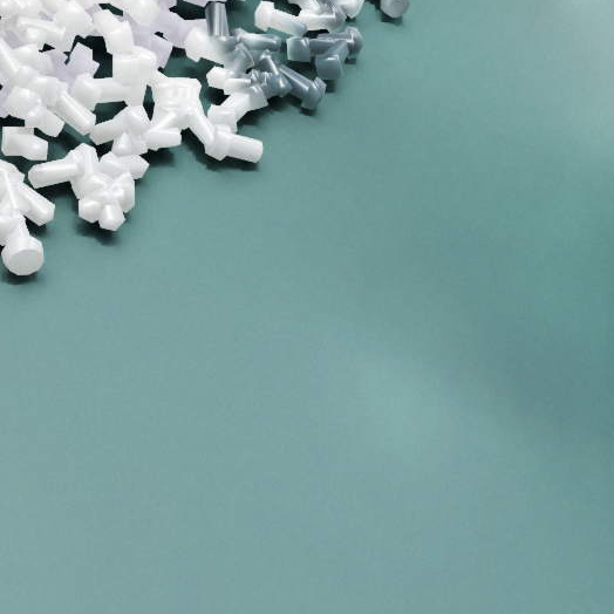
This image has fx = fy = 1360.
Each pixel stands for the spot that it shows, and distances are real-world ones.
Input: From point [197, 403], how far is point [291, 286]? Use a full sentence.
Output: The straight-line distance between point [197, 403] and point [291, 286] is 23mm.
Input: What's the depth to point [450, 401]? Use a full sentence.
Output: The camera is separated from point [450, 401] by 166mm.
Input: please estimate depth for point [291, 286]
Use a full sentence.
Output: The depth of point [291, 286] is 169mm.
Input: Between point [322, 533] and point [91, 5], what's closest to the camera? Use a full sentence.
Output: Of point [322, 533] and point [91, 5], the shallower in depth is point [322, 533].
